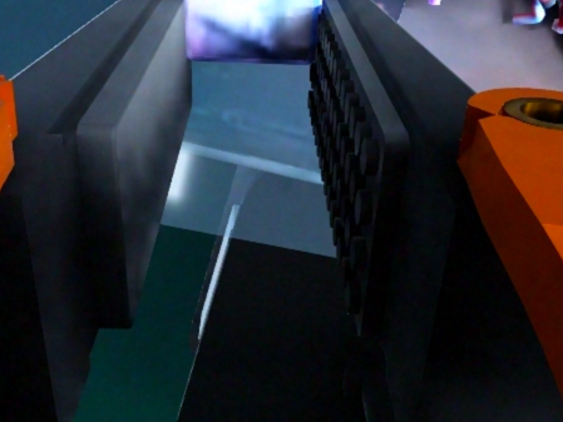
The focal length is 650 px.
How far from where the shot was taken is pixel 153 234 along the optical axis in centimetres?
7.2

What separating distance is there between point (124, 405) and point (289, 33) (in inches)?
46.10

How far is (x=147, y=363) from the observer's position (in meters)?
1.127

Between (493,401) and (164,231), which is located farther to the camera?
(164,231)

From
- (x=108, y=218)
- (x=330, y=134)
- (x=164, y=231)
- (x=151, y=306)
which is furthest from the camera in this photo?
(x=151, y=306)

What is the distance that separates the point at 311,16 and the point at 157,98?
3.6 cm

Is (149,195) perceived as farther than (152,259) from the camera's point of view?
No

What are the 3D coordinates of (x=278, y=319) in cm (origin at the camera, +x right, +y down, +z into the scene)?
(-0.2, 9.9, 59.2)

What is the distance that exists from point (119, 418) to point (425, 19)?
3.752 feet

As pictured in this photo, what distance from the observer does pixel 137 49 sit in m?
0.071

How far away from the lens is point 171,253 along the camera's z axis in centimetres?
102.0

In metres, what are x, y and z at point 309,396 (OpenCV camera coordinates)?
(0.027, 0.181, 0.638)

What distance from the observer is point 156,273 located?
1.038 m

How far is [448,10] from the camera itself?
0.184 m

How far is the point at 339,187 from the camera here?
2.75 inches

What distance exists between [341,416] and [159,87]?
2.041ft

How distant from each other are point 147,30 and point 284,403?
602 mm

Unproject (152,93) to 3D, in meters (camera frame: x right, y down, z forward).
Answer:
(-0.014, -0.012, 0.069)

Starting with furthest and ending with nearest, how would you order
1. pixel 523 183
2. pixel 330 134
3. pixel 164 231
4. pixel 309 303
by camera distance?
pixel 164 231, pixel 309 303, pixel 330 134, pixel 523 183

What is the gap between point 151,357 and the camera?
112.0 centimetres

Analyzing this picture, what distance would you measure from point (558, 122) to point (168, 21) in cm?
5.4

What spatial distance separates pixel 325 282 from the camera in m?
0.574
